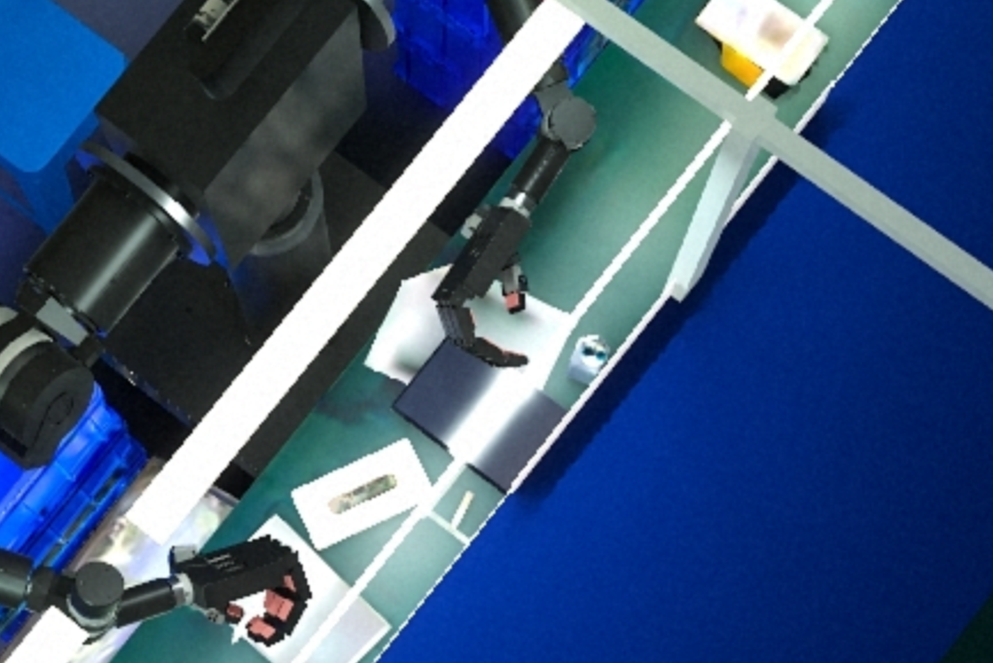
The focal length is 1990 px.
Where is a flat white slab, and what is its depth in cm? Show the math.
Location: (379, 478)
Opposite edges: (305, 520), (421, 467)
Size in the image = √((421 - 305)² + (520 - 467)²) = 128 px
Real size ≈ 19.7 cm
Depth = focal length × real size / size in the image = 1990 × 19.7 / 128 = 306.3 cm
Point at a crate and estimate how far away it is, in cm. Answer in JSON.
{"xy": [420, 72], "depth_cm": 387.6}
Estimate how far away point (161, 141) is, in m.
2.375
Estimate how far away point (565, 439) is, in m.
2.672
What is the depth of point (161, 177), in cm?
243.3
